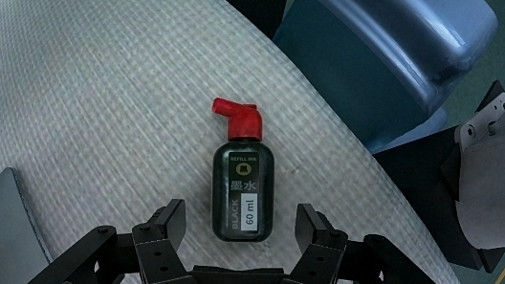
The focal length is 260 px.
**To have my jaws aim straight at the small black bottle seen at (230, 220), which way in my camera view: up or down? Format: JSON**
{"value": "down"}

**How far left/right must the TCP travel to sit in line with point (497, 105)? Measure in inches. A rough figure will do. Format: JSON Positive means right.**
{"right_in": 13}

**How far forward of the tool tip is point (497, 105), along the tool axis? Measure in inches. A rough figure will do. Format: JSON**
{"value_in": 4}

